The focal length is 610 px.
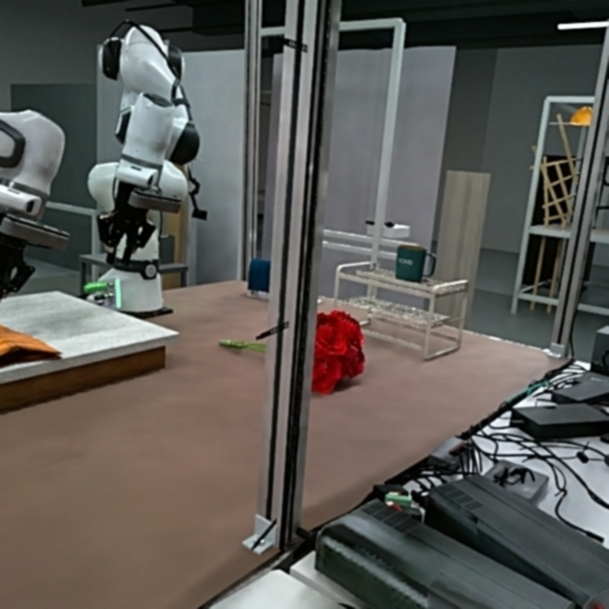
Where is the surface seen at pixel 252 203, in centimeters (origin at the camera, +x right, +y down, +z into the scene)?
(-18.9, -37.0, 223.9)

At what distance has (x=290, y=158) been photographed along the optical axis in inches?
25.32

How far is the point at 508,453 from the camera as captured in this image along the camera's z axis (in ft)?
3.43

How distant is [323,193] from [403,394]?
711mm

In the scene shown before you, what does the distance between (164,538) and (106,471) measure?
0.19 metres

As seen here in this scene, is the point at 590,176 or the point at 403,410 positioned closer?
the point at 403,410

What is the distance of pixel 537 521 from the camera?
29.04 inches

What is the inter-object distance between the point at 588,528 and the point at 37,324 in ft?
3.54

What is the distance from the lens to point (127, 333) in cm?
127.0

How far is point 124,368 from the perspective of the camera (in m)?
1.23

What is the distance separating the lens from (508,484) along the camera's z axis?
0.90 meters

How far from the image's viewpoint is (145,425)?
1.03 m

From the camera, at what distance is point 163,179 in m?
1.62

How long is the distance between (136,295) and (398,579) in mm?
1214

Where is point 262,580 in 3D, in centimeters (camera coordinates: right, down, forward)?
(-4.7, 30.7, 68.2)

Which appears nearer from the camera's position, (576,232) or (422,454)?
(422,454)

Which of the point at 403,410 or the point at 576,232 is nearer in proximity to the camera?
the point at 403,410
